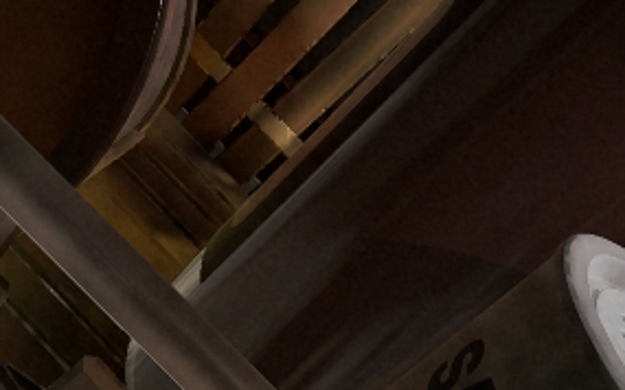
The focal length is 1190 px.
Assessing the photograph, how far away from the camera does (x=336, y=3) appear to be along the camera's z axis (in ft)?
1.004

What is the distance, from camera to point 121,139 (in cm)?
18.4

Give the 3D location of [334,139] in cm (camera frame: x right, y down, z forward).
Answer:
(0.3, -0.8, 18.2)

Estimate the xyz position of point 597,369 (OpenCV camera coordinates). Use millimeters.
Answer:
(26, 16, 112)

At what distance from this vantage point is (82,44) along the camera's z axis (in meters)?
0.200

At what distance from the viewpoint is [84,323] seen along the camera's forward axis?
229 millimetres

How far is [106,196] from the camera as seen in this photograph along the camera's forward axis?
0.857 ft

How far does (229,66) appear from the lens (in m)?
0.308

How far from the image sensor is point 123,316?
7.1 centimetres

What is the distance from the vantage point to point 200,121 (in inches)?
12.14

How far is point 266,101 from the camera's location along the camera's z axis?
32.3 cm
